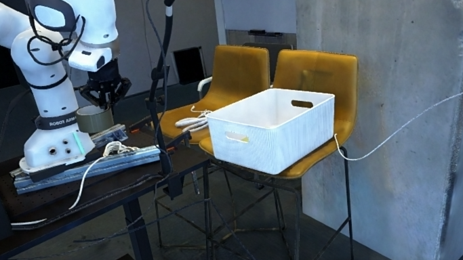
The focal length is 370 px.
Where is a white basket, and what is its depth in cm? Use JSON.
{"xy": [244, 114], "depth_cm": 139.3}
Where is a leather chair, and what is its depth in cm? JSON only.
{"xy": [345, 80], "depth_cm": 138.6}
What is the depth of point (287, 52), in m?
1.540
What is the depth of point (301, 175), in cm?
112.5
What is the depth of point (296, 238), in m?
1.215
